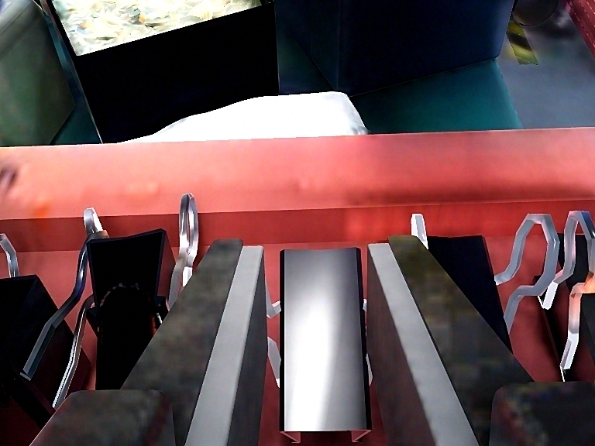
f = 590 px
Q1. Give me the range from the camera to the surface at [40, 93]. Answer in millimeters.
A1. 289 millimeters.

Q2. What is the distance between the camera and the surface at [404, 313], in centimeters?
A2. That's 6.3 centimeters.

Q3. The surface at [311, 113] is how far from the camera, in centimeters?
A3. 29.6 centimeters or so.

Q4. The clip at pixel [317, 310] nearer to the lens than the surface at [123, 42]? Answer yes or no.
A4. Yes

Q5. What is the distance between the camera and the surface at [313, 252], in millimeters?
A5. 109 millimeters from the camera.

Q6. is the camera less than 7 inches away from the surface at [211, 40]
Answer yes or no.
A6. No

